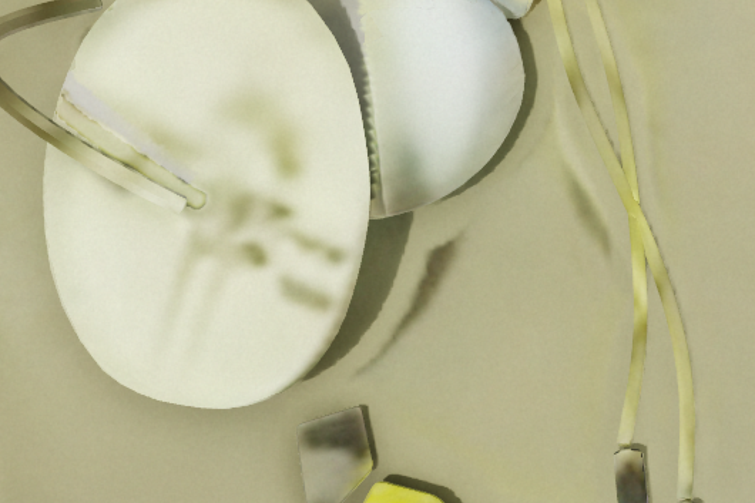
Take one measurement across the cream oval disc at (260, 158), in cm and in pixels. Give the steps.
Actual size ≈ 16.2 cm
Edge pixels: (47, 242), (521, 56)
Apparent size = √((521 − 47)² + (242 − 56)²) = 509 px
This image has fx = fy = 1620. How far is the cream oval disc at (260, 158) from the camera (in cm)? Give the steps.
Distance from the camera = focal length × actual size / apparent size = 1620 × 16.2 / 509 = 51.6 cm
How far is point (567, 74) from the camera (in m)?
0.570
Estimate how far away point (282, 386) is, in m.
0.480
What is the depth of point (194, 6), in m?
0.491
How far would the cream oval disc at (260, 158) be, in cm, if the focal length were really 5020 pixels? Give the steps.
Distance from the camera = focal length × actual size / apparent size = 5020 × 16.2 / 509 = 159.8 cm
